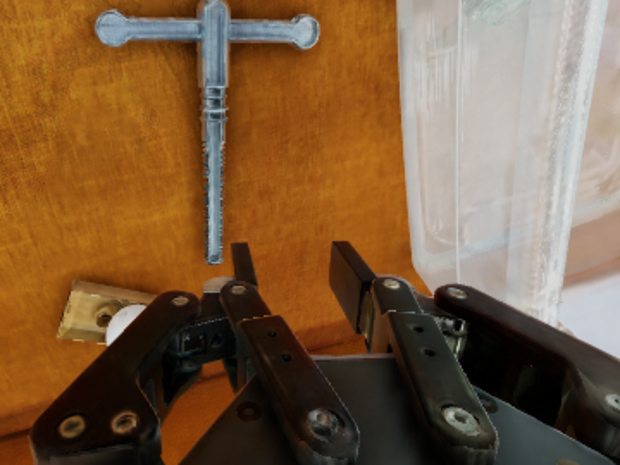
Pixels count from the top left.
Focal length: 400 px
Calculate the distance from the grey toy vice handle at pixel (x=111, y=23) to the spot at (x=410, y=381). Answer: Around 19.4 centimetres.
Is the spot at (x=412, y=388) nearer the camera than the grey toy vice handle at pixel (x=111, y=23), or is it the reverse? Answer: It's the spot at (x=412, y=388).
Range to the spot at (x=410, y=381)? Answer: It's 9.1 centimetres away.
how far away is the spot at (x=250, y=383) from the camera in this shot Answer: Roughly 9.2 centimetres.
does the spot at (x=340, y=378) exceed 21 centimetres in distance from the camera
Answer yes or no. Answer: no
Find the depth of the spot at (x=269, y=62). Answer: The spot at (x=269, y=62) sits about 21.7 centimetres away.
How far back from the lens is the spot at (x=360, y=49)? Answer: It's about 23.3 centimetres away.
